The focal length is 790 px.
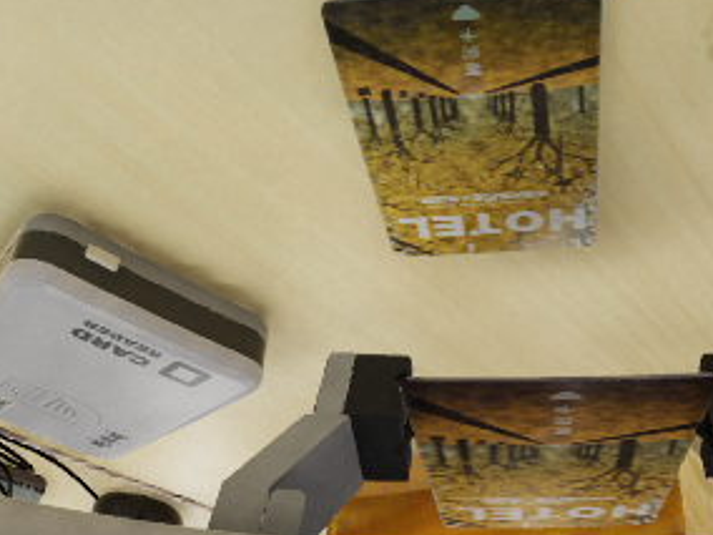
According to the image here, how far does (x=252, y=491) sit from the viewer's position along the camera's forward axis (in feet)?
0.381

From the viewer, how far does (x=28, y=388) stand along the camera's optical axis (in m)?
0.264

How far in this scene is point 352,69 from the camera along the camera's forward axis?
157mm

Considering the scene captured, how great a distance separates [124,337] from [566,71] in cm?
14.3

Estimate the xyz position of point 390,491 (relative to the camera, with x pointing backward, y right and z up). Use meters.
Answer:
(-0.342, 0.013, -0.099)

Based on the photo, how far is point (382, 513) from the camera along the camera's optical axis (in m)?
0.334

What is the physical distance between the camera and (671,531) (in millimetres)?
263

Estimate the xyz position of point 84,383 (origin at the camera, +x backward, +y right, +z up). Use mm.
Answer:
(-252, -92, -39)

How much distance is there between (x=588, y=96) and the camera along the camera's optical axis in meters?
0.156

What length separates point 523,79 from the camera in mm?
154

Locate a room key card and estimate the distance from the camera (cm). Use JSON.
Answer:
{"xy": [561, 430], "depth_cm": 13.9}

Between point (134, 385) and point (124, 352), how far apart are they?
0.023 m

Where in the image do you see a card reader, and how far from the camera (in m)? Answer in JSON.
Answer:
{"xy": [119, 357], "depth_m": 0.232}

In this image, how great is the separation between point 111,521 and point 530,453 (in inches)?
3.22

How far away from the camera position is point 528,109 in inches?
6.34
